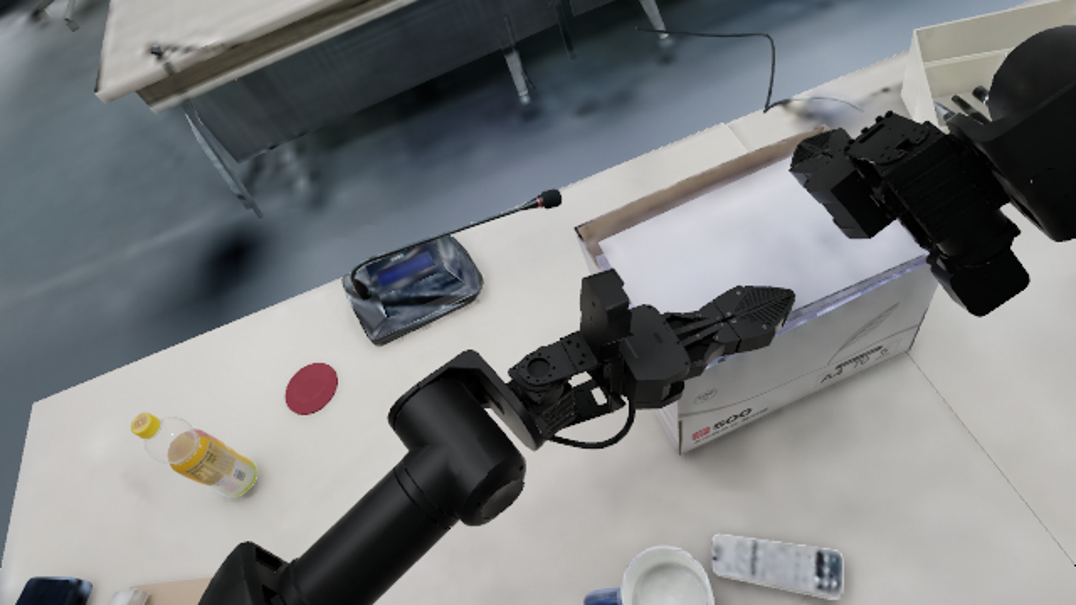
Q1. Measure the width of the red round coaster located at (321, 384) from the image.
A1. ~91mm

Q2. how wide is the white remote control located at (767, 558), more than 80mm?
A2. No

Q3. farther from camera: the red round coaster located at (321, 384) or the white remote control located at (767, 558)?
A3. The red round coaster

